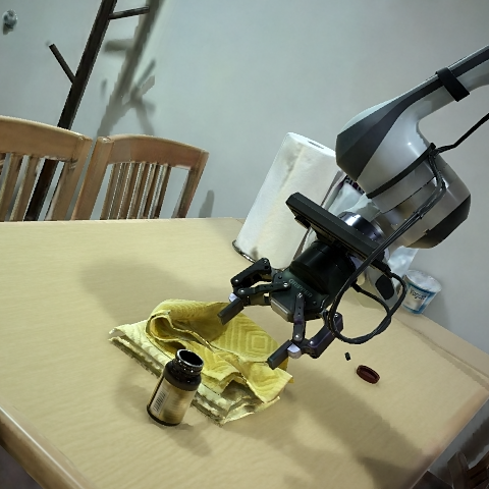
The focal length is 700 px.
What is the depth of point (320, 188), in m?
1.517
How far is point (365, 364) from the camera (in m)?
1.291
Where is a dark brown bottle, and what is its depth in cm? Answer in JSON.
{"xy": [162, 410], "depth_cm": 83.0}
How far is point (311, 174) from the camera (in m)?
1.495
